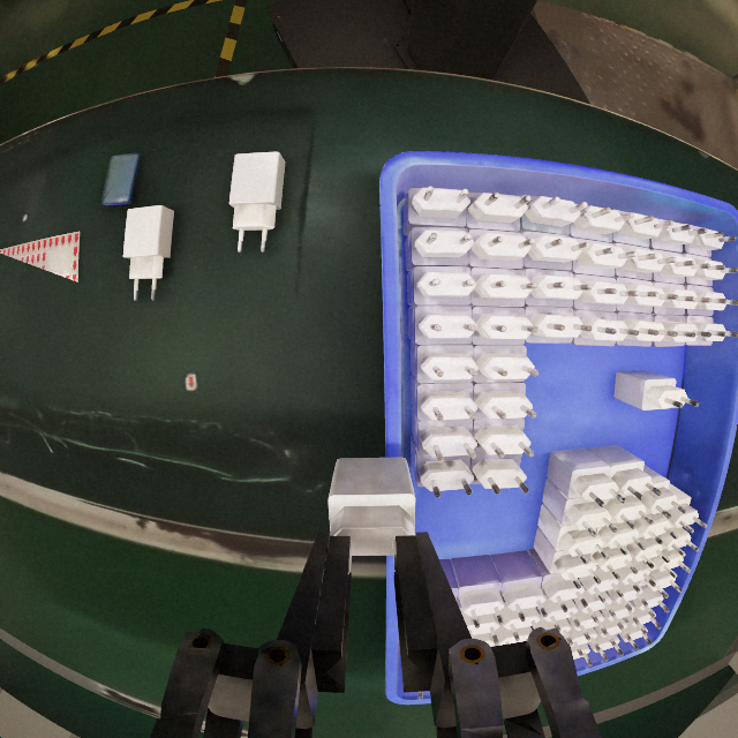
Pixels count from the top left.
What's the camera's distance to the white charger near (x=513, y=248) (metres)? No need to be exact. Approximately 0.21 metres.
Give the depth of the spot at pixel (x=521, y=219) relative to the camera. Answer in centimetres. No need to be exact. Approximately 23 centimetres.
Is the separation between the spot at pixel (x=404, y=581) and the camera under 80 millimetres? No.
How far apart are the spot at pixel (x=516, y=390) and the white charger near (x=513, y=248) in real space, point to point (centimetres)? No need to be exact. Approximately 9 centimetres.
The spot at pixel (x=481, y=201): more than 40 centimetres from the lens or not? No.
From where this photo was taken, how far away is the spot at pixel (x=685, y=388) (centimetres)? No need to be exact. Approximately 28 centimetres.
